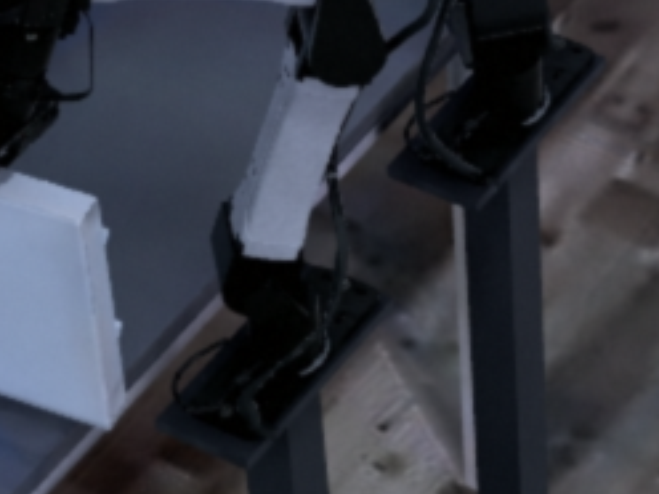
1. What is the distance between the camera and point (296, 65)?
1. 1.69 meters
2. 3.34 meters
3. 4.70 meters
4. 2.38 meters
2
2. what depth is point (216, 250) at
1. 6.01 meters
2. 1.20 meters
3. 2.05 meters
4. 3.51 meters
4
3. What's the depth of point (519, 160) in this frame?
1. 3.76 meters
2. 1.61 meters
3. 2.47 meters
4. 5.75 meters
1
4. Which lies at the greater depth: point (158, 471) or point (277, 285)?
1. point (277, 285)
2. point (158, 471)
2
